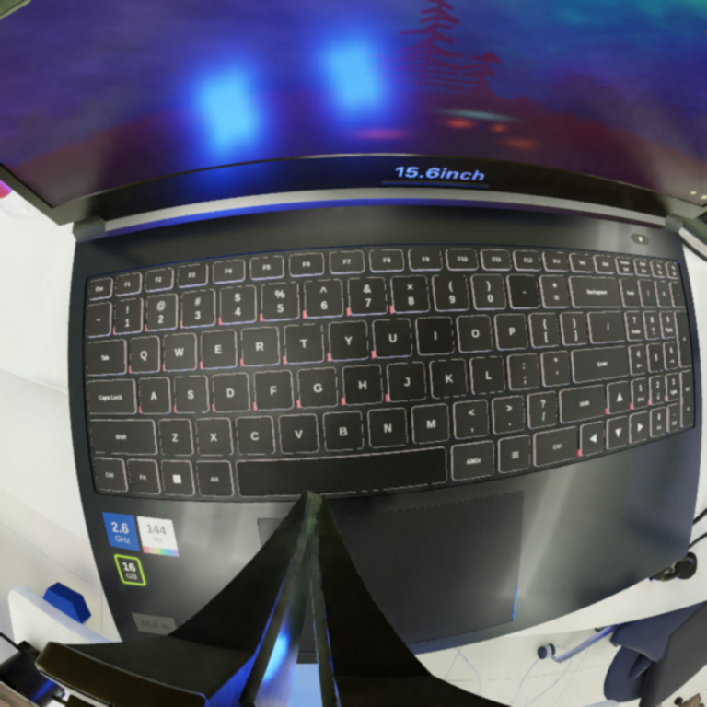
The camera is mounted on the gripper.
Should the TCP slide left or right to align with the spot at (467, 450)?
right
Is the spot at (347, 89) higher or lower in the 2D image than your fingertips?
higher
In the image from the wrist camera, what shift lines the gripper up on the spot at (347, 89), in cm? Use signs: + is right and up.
(+0.9, +11.9)
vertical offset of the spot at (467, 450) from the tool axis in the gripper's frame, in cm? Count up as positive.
-1.4
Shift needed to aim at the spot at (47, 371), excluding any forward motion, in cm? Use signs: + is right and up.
(-16.7, +0.8)
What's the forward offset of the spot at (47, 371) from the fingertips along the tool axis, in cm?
6.8
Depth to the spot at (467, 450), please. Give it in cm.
14.6
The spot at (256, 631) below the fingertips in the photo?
yes
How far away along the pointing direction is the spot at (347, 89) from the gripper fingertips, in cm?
3.9
